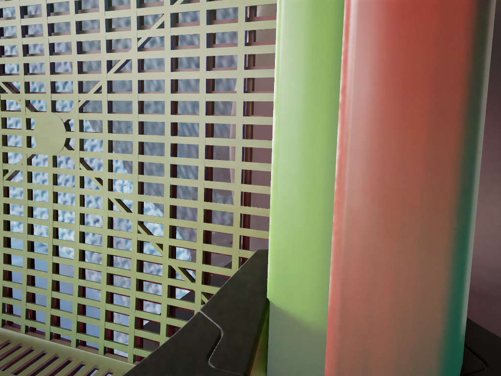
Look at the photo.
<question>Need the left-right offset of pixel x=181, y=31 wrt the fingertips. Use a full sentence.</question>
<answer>The lateral shift required before the jaws line up with pixel x=181, y=31 is 0.038 metres to the left.</answer>
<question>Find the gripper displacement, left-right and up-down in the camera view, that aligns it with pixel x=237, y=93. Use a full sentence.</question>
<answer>To aim the arm at pixel x=237, y=93, jog it 0.017 metres to the left and 0.028 metres up.</answer>
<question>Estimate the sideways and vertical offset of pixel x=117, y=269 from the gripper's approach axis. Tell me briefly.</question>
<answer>It's 0.068 metres to the left and 0.046 metres down.</answer>
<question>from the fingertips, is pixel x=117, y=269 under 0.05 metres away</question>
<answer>No</answer>
